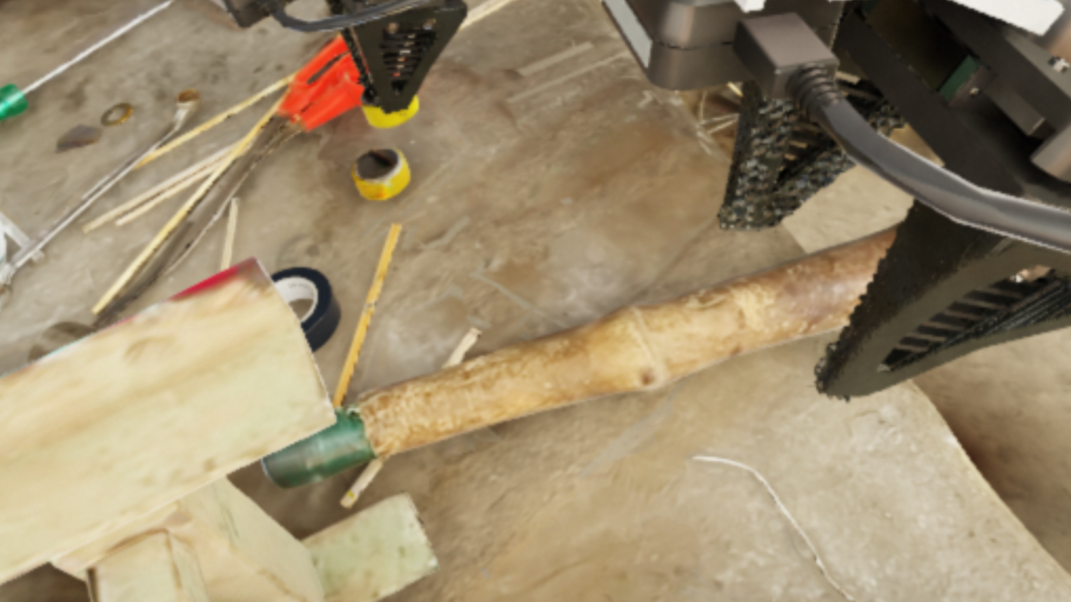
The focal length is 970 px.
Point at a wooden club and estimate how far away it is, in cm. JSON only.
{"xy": [463, 396], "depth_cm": 45.4}
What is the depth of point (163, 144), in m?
0.74
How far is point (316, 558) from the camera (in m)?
0.38
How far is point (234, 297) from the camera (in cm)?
24.2
